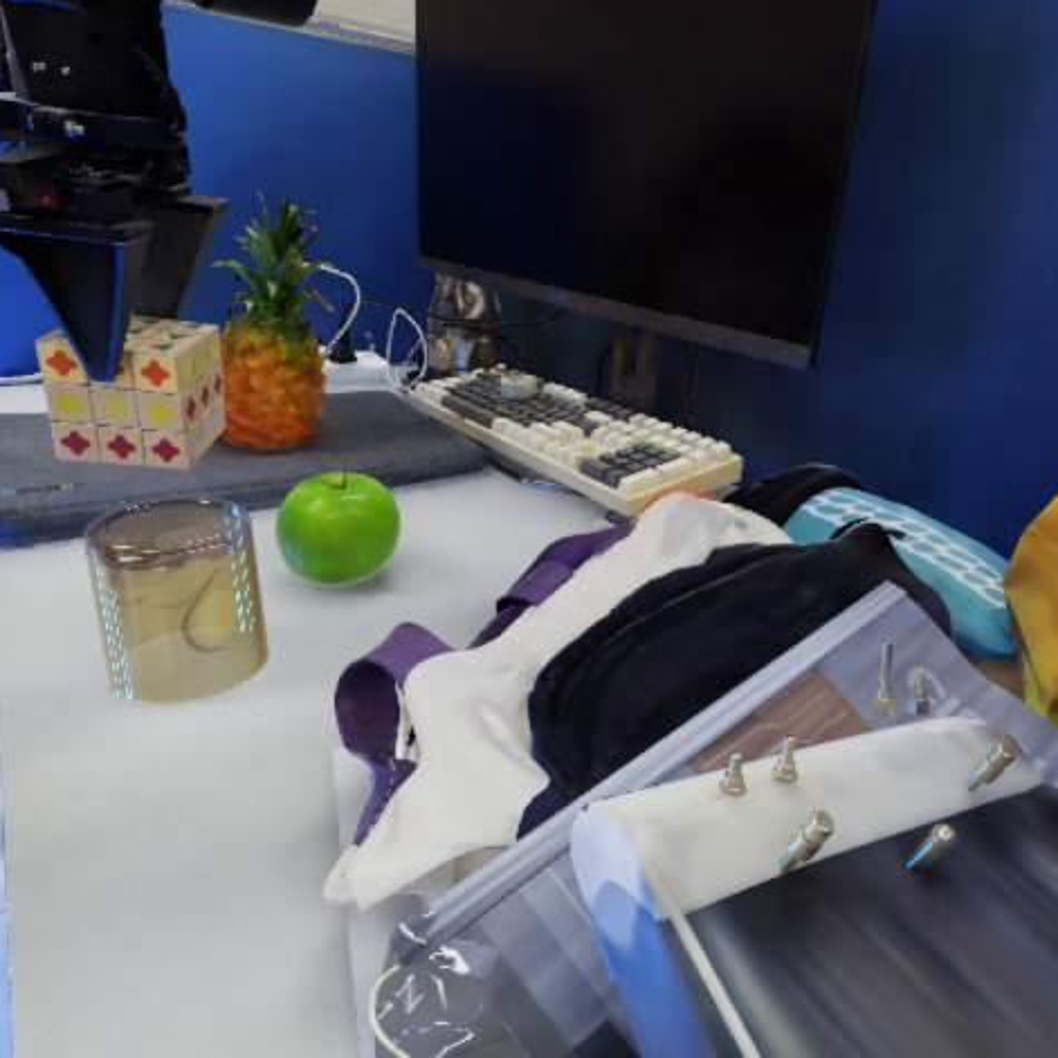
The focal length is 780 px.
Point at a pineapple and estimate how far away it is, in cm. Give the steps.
Location: (266, 344)
Opposite edges: (271, 220), (280, 446)
Size in the image = √((280 - 271)² + (446 - 220)²) = 226 px
Actual size ≈ 19.8 cm
Distance from the camera = focal length × actual size / size in the image = 780 × 19.8 / 226 = 68.3 cm
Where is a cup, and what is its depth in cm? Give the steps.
Location: (210, 632)
Opposite edges: (162, 496), (192, 702)
Size in the image = √((192 - 162)² + (702 - 496)²) = 208 px
Actual size ≈ 11.4 cm
Distance from the camera = focal length × actual size / size in the image = 780 × 11.4 / 208 = 42.8 cm
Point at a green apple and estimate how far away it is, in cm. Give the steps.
Location: (335, 535)
Opposite edges: (326, 474), (348, 583)
Size in the image = √((348 - 326)² + (583 - 474)²) = 111 px
Actual size ≈ 7.7 cm
Distance from the camera = focal length × actual size / size in the image = 780 × 7.7 / 111 = 54.1 cm
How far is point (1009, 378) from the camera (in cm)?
56.6
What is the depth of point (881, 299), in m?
0.638
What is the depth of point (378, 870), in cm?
26.4
